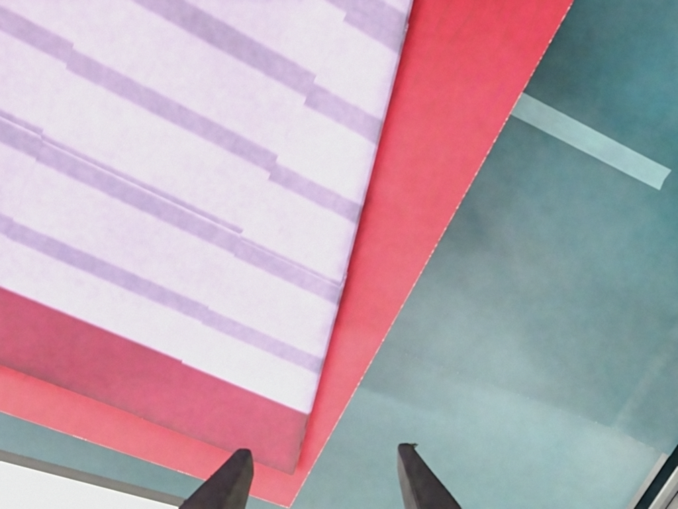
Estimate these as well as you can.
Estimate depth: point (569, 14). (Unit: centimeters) 21 centimeters
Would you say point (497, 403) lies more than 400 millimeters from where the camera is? no
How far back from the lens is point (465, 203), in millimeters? 228 millimeters
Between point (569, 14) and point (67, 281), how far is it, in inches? 10 inches
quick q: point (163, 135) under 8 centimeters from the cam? no
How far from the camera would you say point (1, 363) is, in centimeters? 14 centimeters
